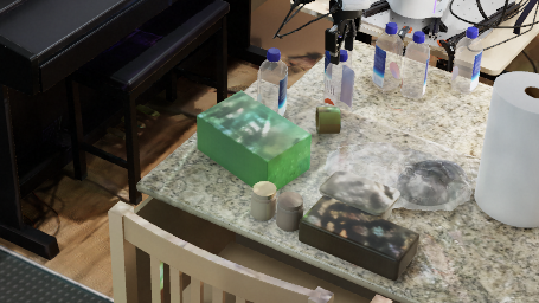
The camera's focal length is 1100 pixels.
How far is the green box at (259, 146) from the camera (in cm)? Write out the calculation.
Physical size ≈ 25.2 cm
Opposite edges: (203, 111), (302, 173)
Size in the image = √((302 - 203)² + (173 - 111)²) = 117 px
Depth = focal length × physical size / size in the image = 1100 × 25.2 / 117 = 236.9 cm
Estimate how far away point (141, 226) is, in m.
2.032
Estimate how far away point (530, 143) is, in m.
2.117
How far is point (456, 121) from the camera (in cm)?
274.5
